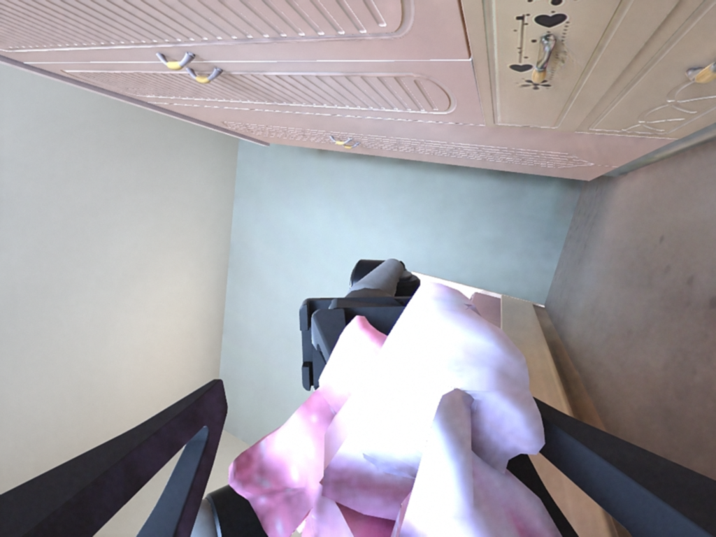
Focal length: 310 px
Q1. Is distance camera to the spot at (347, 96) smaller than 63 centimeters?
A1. No.

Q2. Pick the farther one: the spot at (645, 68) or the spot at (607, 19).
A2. The spot at (645, 68).

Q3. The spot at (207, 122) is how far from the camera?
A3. 168.6 centimeters.

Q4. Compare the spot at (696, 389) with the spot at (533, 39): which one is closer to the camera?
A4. The spot at (533, 39).

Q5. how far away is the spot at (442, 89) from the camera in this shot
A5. 64.2 centimeters.

